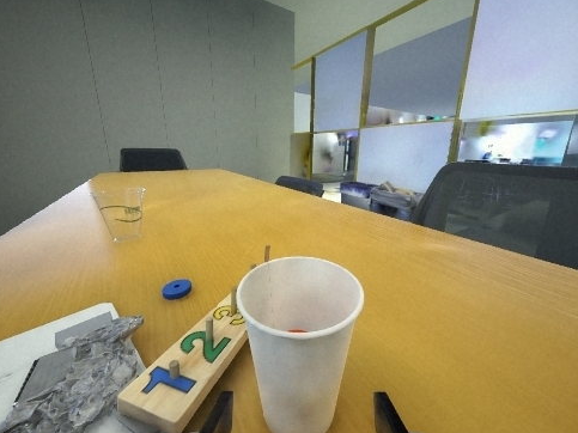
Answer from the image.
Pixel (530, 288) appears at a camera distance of 32.8 cm.
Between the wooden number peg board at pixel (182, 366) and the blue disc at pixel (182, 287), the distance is 15.0 cm.
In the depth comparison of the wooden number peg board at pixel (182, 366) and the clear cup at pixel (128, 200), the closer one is the wooden number peg board.
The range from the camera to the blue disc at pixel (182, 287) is 33.2 cm.
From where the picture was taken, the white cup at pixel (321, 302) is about 20.3 cm away.
